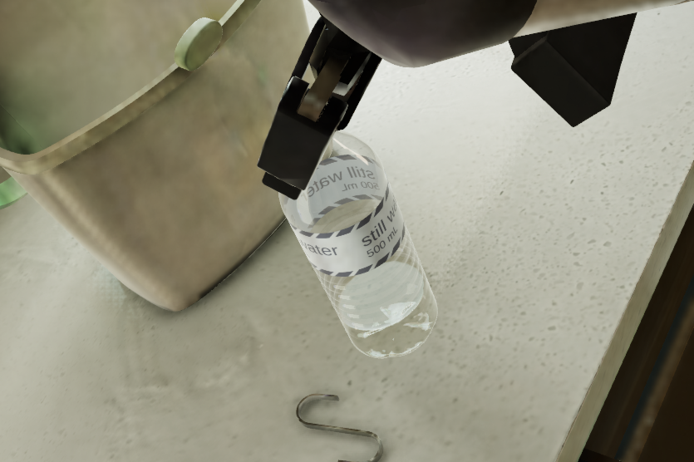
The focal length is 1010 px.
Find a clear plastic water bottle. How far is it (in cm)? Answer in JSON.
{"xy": [372, 274], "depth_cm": 59.7}
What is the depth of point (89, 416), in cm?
73.9
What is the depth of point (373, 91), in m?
0.855
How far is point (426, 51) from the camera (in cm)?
24.5
